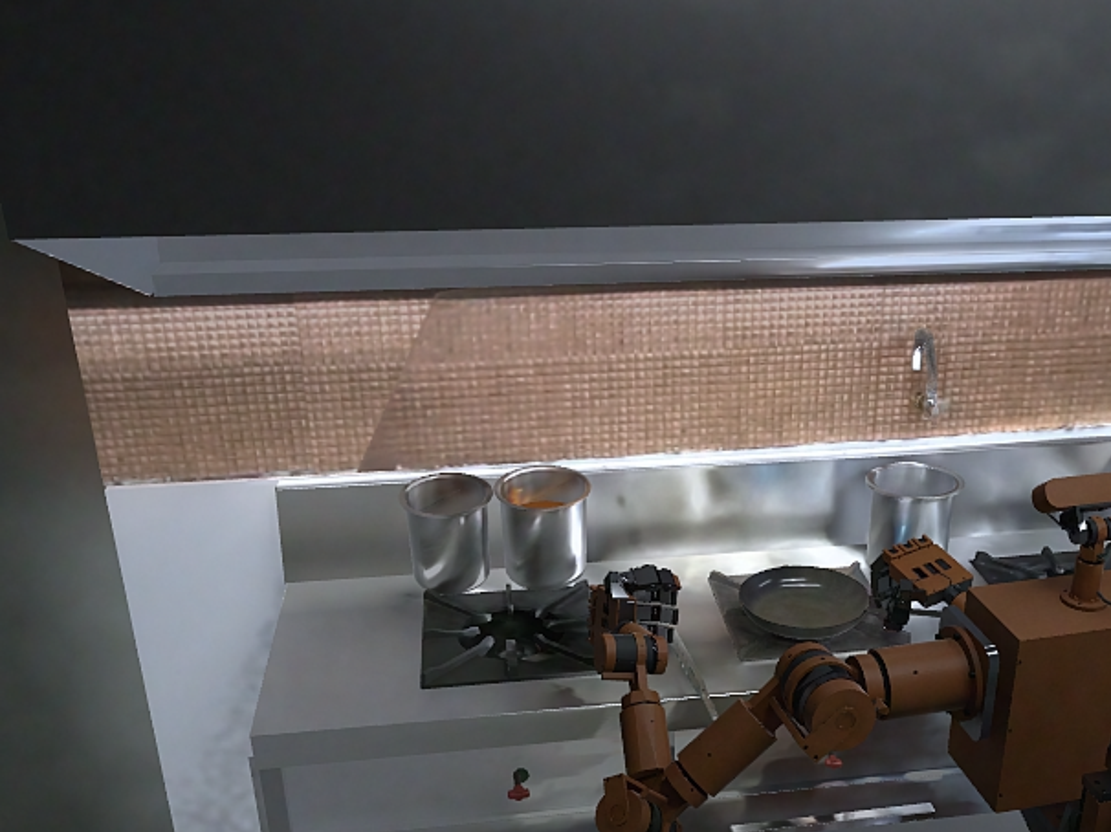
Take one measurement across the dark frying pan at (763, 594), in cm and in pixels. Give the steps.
Real size ≈ 27.8 cm
Edges: (740, 602), (870, 602)
Size in the image = 870 - 740 = 130 px
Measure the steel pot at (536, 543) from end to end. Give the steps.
Real size ≈ 28.6 cm
Edges: (542, 465), (542, 589)
Size in the image = 589 - 465 = 124 px
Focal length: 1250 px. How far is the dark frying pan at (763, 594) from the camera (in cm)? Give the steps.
Distance from the camera = focal length × real size / size in the image = 1250 × 27.8 / 130 = 267.3 cm
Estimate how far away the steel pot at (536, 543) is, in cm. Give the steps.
Distance from the camera = focal length × real size / size in the image = 1250 × 28.6 / 124 = 288.3 cm
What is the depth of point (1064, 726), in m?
1.80
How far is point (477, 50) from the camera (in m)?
1.74
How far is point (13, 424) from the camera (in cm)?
266.6
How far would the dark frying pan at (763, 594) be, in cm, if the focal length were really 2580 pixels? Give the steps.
Distance from the camera = focal length × real size / size in the image = 2580 × 27.8 / 130 = 551.7 cm
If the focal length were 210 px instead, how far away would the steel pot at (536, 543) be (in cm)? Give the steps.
Distance from the camera = focal length × real size / size in the image = 210 × 28.6 / 124 = 48.4 cm
